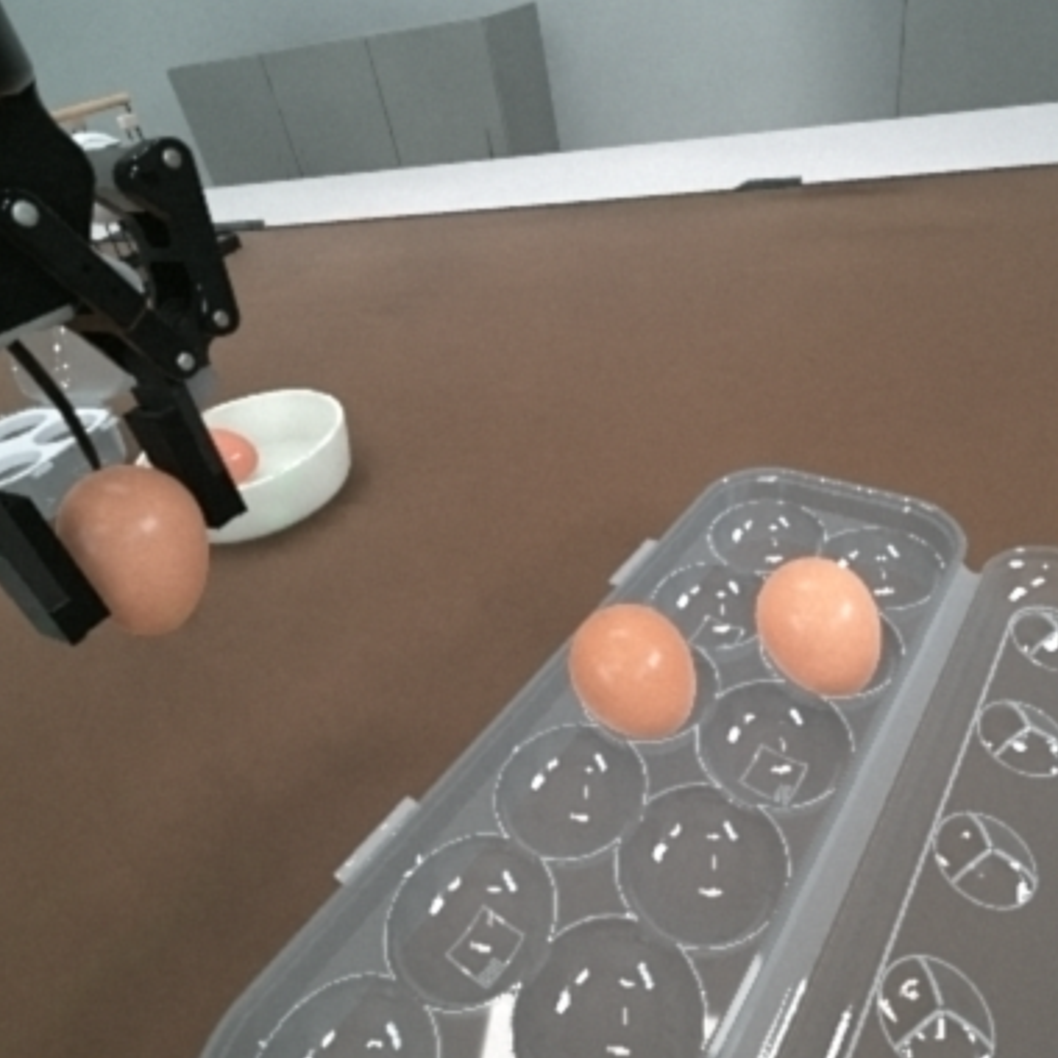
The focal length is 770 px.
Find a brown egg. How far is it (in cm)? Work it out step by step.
Position in the image: (132, 522)
Opposite edges: (98, 471), (186, 620)
Size in the image = sqrt((186 - 98)**2 + (620 - 471)**2) = 173 px
True size ~ 5.4 cm
Depth = focal length * true size / size in the image = 770 * 5.4 / 173 = 24.0 cm
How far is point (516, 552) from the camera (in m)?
0.385
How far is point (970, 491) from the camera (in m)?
0.371
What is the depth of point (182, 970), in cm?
24.1
